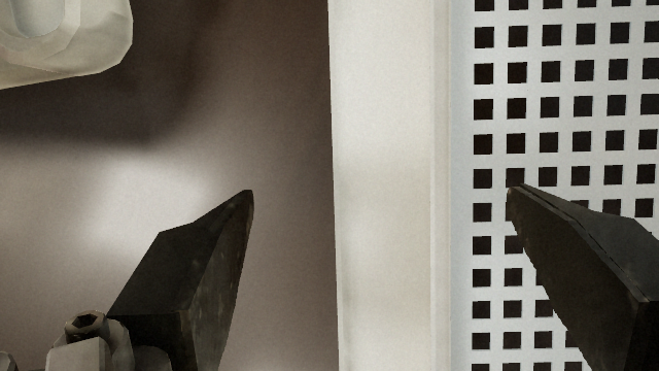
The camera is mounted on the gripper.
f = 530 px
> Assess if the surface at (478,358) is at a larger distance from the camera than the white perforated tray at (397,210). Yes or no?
Yes.
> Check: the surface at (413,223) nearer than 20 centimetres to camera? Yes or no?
Yes.
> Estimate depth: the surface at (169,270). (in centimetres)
8.8 centimetres.
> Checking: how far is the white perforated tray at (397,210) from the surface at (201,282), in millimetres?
54 millimetres.
